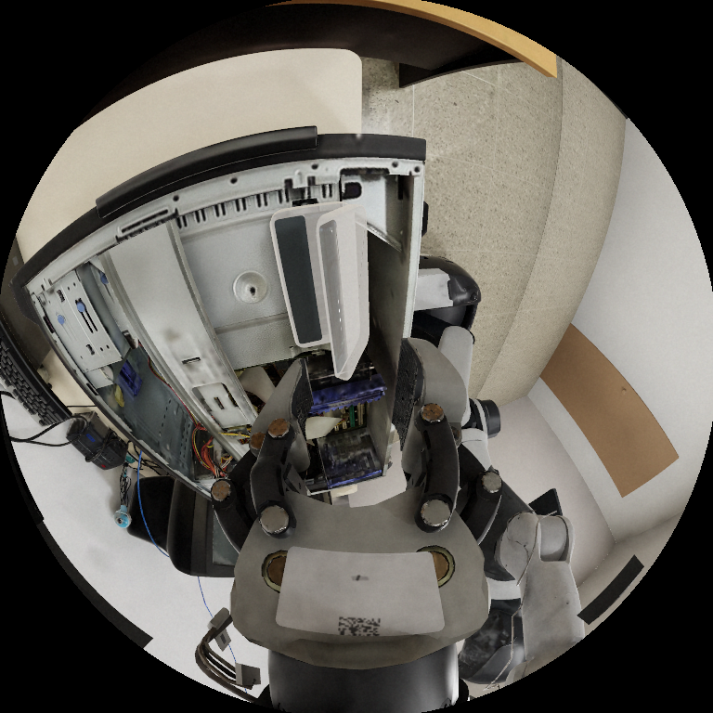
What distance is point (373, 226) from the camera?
0.672ft

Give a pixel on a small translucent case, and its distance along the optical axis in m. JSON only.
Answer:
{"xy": [335, 291], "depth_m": 0.143}

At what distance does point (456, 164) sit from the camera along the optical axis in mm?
894

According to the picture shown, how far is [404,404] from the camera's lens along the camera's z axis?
11.2 centimetres

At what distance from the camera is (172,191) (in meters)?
0.115

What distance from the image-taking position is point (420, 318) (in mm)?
1067

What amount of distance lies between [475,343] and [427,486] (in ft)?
6.631

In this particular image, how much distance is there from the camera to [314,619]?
3.6cm

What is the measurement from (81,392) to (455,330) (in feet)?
4.200

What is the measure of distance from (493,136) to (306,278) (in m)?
1.437

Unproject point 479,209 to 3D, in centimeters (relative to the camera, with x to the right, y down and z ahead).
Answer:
(67.2, -80.3, 108.4)

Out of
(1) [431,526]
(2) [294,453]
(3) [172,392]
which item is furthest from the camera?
(3) [172,392]

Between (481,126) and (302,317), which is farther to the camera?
(481,126)

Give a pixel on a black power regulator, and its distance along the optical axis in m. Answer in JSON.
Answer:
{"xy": [89, 440], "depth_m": 0.356}

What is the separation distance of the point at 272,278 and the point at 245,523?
0.593 feet

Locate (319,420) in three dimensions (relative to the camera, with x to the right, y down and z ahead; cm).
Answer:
(-5.1, 8.8, 33.6)

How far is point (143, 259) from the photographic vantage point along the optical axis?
0.126 metres

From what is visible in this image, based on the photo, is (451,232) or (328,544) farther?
(451,232)

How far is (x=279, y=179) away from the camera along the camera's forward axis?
139mm
